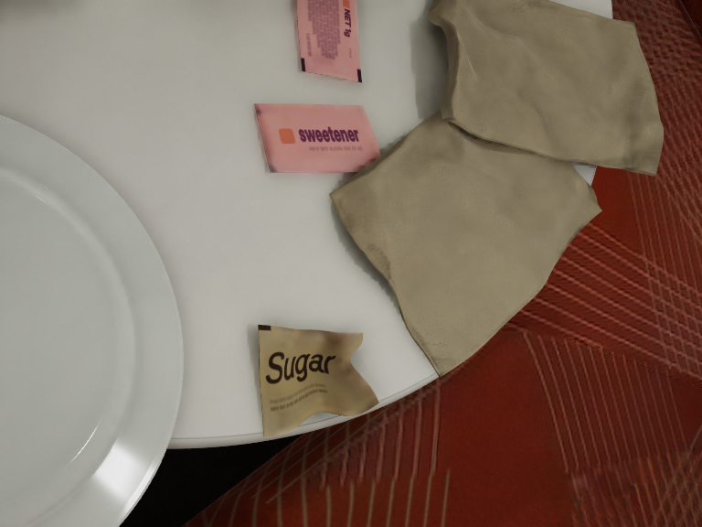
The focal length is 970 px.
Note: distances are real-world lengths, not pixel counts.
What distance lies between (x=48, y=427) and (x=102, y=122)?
13.2 cm

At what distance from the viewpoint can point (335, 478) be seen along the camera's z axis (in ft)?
2.398

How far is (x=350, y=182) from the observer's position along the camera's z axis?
0.464m

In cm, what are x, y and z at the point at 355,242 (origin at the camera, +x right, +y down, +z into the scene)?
(0.2, -1.0, 46.4)

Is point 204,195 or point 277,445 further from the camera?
point 277,445

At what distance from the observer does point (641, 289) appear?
971mm

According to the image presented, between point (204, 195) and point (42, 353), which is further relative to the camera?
point (204, 195)

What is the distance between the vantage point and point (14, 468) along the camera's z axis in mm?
339

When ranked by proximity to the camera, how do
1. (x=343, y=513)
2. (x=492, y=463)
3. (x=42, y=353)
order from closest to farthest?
(x=42, y=353) < (x=343, y=513) < (x=492, y=463)

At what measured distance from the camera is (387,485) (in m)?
0.746

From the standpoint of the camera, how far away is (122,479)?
369 mm

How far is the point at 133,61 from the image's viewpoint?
42.4 centimetres

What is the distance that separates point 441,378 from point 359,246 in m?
0.384

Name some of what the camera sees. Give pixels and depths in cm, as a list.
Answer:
- brown sugar packet (318,367): 42.6 cm
- beige napkin (420,223): 47.0 cm
- pink packet (337,59): 48.3 cm

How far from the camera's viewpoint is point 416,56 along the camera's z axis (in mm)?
517

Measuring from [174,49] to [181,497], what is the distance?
2.705 ft

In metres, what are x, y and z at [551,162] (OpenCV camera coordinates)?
(0.114, -0.057, 0.551)

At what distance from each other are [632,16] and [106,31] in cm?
80.8
